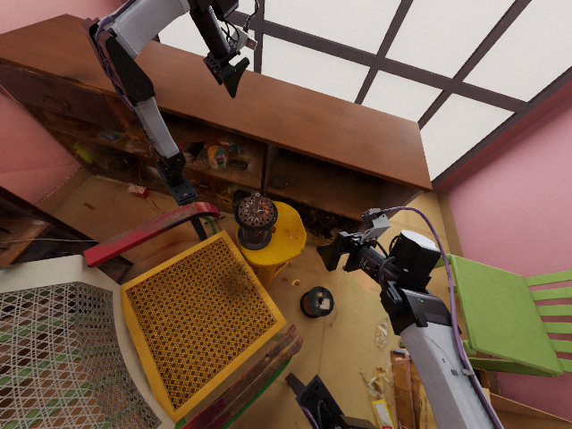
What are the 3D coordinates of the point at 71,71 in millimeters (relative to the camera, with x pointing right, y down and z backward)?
(-872, -585, -797)

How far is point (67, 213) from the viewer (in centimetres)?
124.9

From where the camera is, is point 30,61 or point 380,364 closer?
point 30,61

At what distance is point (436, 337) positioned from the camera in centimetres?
26.6

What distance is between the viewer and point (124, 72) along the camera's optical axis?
0.421 m

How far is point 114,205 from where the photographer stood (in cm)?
132.7

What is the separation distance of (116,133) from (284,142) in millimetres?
1008

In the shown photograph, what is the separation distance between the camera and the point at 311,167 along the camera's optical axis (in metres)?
1.214

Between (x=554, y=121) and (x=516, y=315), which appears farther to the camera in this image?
(x=554, y=121)

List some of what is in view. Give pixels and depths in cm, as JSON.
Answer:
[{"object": "dark empty spool", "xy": [250, 239], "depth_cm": 81.6}, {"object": "armchair", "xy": [52, 275], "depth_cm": 46.4}, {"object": "yellow packet", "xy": [383, 422], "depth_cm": 96.9}, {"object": "green chair", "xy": [496, 322], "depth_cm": 88.0}, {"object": "brown motor stator", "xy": [259, 214], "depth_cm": 70.6}, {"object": "black wire spool", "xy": [312, 301], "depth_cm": 106.4}]

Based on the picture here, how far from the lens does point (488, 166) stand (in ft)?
4.889

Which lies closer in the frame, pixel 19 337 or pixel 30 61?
pixel 19 337

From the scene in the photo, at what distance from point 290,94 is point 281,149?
33.4 centimetres

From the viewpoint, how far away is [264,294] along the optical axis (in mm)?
736

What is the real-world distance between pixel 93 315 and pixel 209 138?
100.6 cm

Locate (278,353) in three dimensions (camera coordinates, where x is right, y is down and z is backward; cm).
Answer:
(-1.9, 34.9, -49.1)

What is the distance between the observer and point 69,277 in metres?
0.487

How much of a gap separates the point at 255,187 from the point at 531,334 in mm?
1456
